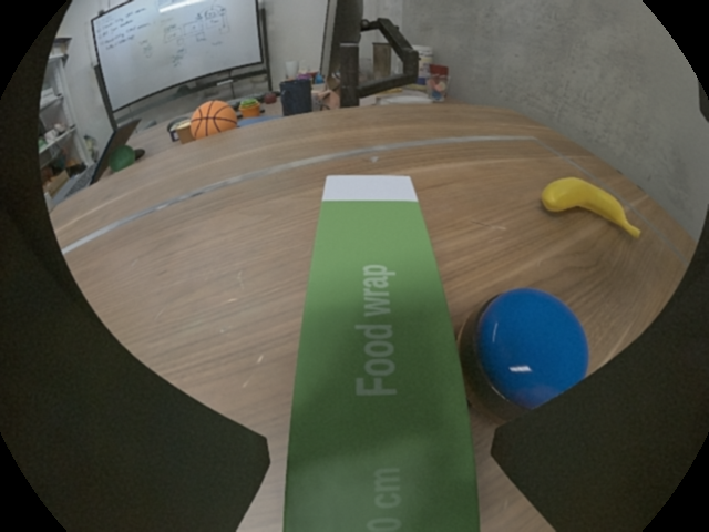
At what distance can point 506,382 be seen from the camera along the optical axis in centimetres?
10.5

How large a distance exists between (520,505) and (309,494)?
0.389 ft

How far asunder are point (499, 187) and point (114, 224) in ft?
1.644

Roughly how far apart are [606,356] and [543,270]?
9.3cm

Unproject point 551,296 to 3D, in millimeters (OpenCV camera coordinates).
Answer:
(117, 18, 130)

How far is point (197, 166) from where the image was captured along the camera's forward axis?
348 millimetres

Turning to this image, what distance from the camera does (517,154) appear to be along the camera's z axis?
0.377 m

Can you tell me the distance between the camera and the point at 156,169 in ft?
1.207

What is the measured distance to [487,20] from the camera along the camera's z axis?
1.892 feet

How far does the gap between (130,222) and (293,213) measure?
8.96 inches

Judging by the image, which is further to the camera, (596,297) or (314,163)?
(314,163)

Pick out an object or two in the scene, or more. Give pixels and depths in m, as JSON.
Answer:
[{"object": "orange toy basketball", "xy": [214, 120], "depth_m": 0.451}, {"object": "toy banana", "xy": [552, 195], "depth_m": 0.235}]

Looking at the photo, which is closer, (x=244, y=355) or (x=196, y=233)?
(x=244, y=355)

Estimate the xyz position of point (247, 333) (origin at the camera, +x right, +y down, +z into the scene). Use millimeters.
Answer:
(-69, 43, 161)

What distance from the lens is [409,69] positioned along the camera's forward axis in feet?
2.069

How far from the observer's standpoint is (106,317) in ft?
0.530

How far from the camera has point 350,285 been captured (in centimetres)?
11.2
